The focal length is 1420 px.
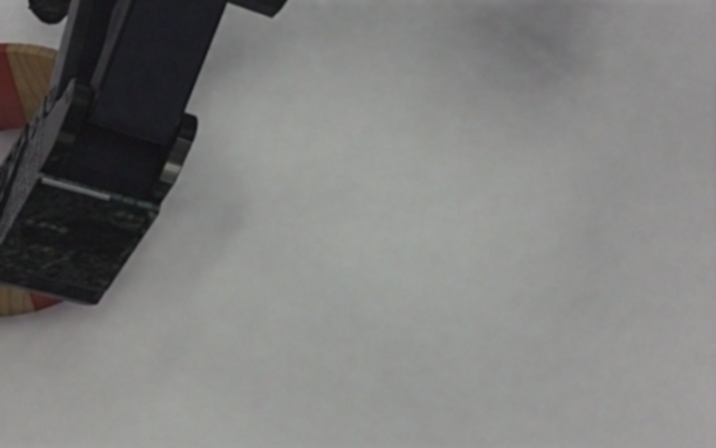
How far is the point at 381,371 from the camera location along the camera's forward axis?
1.277 ft

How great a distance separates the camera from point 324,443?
0.38 m

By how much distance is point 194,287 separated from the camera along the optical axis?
1.337 feet

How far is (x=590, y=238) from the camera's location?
0.42 m

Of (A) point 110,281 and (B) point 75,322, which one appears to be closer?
(A) point 110,281

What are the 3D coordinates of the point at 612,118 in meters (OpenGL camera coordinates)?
(0.079, 0.033, -0.444)

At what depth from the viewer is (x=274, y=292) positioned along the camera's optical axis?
0.41 metres

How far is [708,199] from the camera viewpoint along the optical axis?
0.42 m

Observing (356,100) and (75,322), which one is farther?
(356,100)

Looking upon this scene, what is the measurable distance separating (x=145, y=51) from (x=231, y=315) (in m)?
0.13

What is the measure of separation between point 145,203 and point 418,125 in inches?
6.19

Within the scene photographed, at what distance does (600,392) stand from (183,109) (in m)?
0.15

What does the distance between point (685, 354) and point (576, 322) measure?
3.1 centimetres

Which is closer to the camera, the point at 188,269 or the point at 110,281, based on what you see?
the point at 110,281

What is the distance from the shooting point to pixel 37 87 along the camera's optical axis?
0.43 meters

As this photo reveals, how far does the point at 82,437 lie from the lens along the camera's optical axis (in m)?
0.38

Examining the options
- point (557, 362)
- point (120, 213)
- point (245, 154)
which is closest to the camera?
point (120, 213)

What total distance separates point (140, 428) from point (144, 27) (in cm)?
13.6

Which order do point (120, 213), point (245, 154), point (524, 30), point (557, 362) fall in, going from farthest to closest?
1. point (524, 30)
2. point (245, 154)
3. point (557, 362)
4. point (120, 213)

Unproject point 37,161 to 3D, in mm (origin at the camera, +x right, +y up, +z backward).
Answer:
(-67, 13, -296)

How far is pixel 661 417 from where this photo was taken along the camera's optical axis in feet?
1.25

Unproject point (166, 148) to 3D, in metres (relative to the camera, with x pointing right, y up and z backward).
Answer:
(-0.040, 0.016, -0.298)

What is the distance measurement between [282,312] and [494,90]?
0.11 meters
